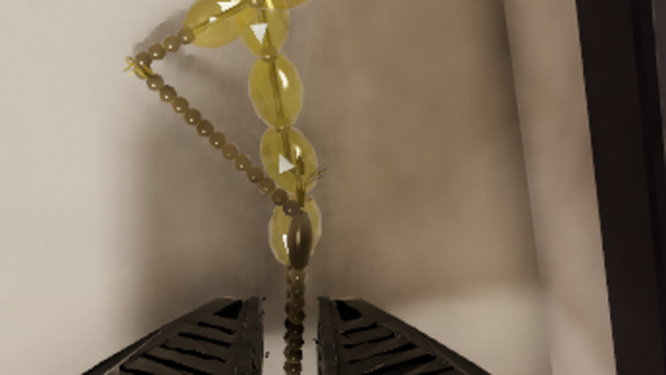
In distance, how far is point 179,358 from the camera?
12.2 centimetres

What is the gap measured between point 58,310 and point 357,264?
36 millimetres

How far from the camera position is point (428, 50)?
14.1cm

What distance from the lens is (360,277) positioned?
150 mm

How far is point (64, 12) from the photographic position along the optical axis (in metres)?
0.130

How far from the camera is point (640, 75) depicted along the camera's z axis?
116 mm

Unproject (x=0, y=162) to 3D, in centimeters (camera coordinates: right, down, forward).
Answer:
(-3.7, -0.3, 13.4)

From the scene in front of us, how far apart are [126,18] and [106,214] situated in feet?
0.076

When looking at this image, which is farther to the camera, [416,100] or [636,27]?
[416,100]

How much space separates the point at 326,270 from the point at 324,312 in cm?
1.6

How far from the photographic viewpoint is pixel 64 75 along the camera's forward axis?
0.132 metres

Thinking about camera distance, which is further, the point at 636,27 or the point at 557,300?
the point at 557,300

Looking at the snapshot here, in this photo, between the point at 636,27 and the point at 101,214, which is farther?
the point at 101,214

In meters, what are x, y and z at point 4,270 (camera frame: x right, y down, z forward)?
(-0.038, 0.010, 0.138)

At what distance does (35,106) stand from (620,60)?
0.205 feet

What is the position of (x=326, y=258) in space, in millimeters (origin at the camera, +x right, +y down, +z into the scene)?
(-1, 9, 148)

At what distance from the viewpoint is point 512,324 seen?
15.8 centimetres

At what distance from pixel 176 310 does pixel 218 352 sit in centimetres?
2.3

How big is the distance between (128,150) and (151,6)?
17 millimetres

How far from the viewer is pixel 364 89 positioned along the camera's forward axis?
141 millimetres

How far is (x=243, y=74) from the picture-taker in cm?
13.7
